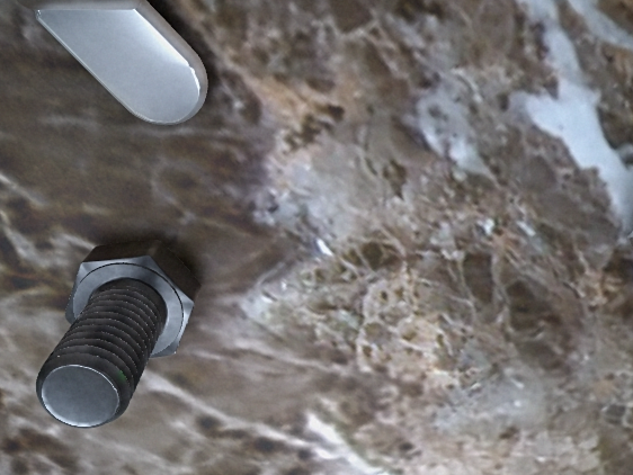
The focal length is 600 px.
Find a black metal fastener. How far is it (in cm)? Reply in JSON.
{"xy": [108, 301], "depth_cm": 10.0}
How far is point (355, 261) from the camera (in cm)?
11.8
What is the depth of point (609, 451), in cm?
14.0
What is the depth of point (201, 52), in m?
0.101
